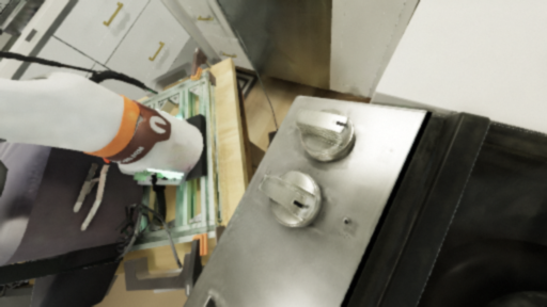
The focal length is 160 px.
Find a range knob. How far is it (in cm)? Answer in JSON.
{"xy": [302, 203], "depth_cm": 11.8}
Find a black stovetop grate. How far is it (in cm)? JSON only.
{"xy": [451, 165], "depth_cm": 10.2}
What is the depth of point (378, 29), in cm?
58.7
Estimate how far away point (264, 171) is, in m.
0.196
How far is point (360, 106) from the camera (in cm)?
16.3
